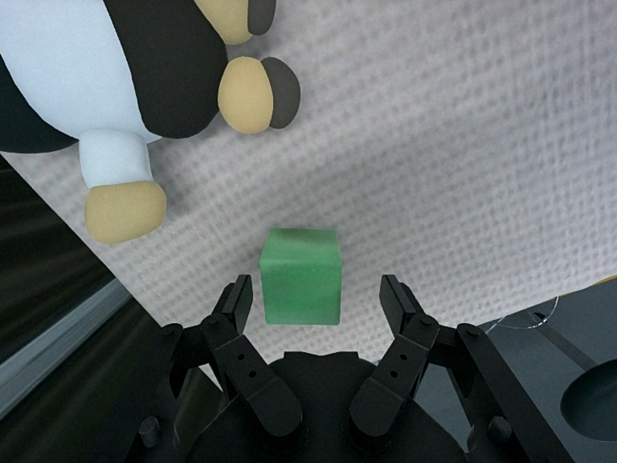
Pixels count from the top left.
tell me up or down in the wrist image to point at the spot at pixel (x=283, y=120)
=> up
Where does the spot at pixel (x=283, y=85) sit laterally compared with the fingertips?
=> 1.8 centimeters left
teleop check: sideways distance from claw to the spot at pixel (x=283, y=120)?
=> 1.9 centimeters left
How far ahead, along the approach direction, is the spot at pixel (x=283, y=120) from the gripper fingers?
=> roughly 1.1 centimeters
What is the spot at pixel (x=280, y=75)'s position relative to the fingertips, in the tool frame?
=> 2.0 centimeters left, then 12.1 centimeters up, then 0.9 centimeters forward
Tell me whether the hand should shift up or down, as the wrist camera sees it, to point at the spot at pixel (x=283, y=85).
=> up
